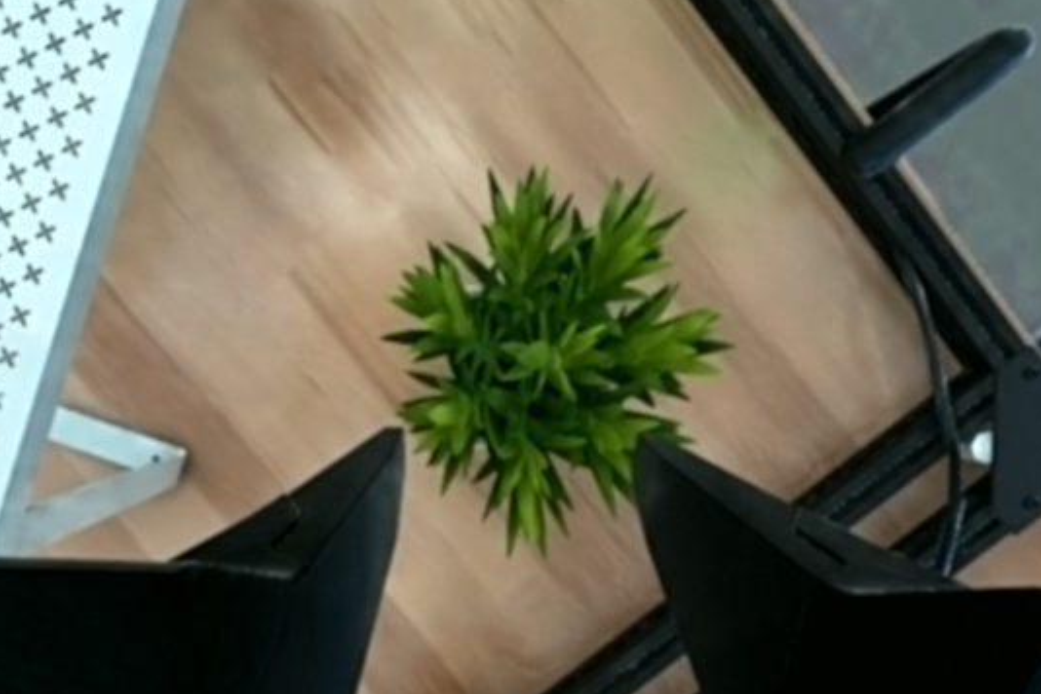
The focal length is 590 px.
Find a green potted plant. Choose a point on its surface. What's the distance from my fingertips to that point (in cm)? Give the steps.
Where the fingertips would meet: pixel (518, 457), depth ≈ 11.5 cm
Green potted plant: pixel (503, 396), depth ≈ 23.3 cm
Ahead = object depth - fingertip depth = 23.3 - 11.5 = 11.8 cm
Right of the fingertips ≈ 0.6 cm
Down from the fingertips ≈ -1.1 cm
Total distance = sqrt(ahead^2 + right^2 + down^2) = sqrt(11.8^2 + 0.6^2 + (-1.1)^2) = 11.9 cm
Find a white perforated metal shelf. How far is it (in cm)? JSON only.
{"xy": [4, 484], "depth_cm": 17.9}
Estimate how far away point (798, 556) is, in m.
0.066
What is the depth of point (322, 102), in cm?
30.3
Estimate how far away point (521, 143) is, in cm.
30.5
